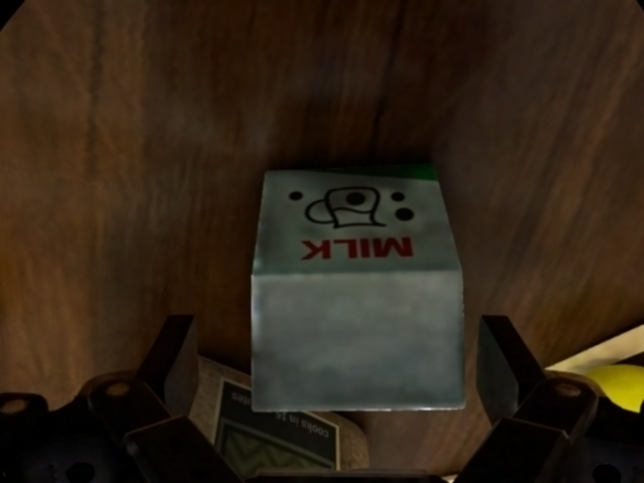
Along the gripper frame's vertical axis, how far is the spot at x=370, y=152 from where the gripper points?
A) down by 0.045m
B) up by 0.045m
Answer: B
How far are the gripper fingertips from the spot at x=543, y=69?
A) 0.094m
B) 0.056m
Answer: A
Sideways move to line up with the spot at x=370, y=152, please. Answer in metres.
Answer: right by 0.011m
From the wrist camera, does the spot at x=614, y=234 show up left or right of the gripper?
A) right
B) left
Answer: A
From the camera's perspective on the wrist, up or down to point at the spot at x=614, y=234?
A) up
B) down
Answer: A
Tool tip moves 0.08m along its heading. Still short of the spot at x=370, y=152 afterwards?
A) Yes
B) No
Answer: B
